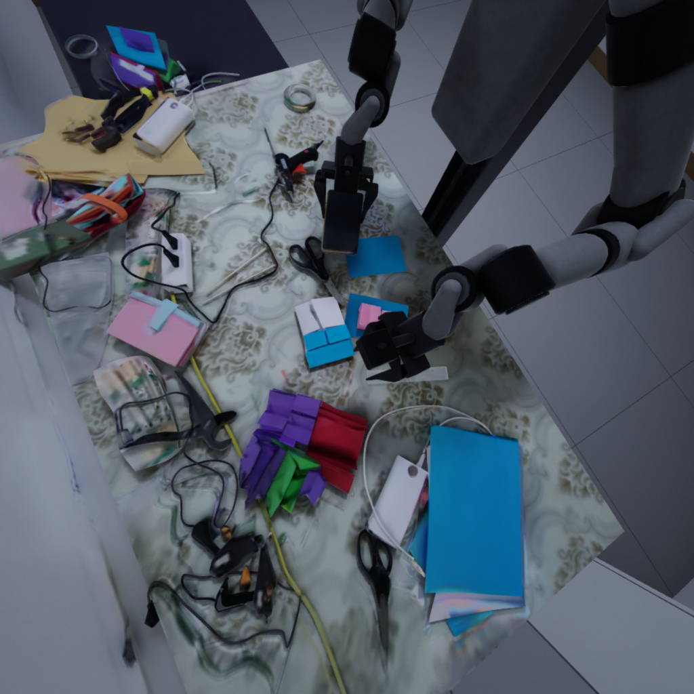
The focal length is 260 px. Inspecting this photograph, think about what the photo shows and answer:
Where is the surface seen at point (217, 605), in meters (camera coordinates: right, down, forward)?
(-0.223, 0.445, 0.444)

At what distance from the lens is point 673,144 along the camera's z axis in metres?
0.302

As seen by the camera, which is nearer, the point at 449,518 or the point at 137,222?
the point at 449,518

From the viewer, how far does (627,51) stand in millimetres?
257

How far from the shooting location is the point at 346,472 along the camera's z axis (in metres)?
0.522

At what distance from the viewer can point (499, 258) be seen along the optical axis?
0.280 metres

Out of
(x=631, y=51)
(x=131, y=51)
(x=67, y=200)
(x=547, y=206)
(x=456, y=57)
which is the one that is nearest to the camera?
(x=631, y=51)

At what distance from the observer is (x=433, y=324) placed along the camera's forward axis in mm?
335

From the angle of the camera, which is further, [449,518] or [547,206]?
[547,206]

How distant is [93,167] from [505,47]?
2.904 feet

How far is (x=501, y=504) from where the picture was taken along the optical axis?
0.546m

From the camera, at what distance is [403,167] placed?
1685 millimetres

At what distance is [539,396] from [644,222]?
4.358 ft

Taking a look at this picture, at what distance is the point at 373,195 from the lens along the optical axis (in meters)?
0.521

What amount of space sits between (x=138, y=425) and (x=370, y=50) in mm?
735

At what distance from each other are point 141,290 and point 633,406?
2304mm

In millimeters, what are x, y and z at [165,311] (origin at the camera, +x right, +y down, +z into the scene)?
(-372, -73, 528)

